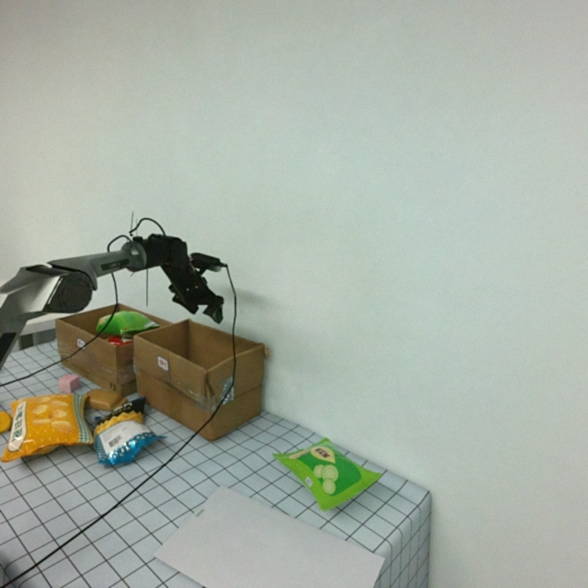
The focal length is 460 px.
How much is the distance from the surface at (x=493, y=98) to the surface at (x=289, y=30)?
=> About 45.5 centimeters.
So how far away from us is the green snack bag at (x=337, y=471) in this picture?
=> Close to 87.2 centimeters.
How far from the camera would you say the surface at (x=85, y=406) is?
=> About 116.1 centimeters.
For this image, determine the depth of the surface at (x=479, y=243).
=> That's 79.5 centimeters.
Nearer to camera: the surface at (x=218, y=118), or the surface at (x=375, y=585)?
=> The surface at (x=375, y=585), it seems.
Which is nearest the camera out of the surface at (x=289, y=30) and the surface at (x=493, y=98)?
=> Closer: the surface at (x=493, y=98)
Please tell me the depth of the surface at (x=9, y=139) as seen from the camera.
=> Somewhere near 185.7 centimeters.
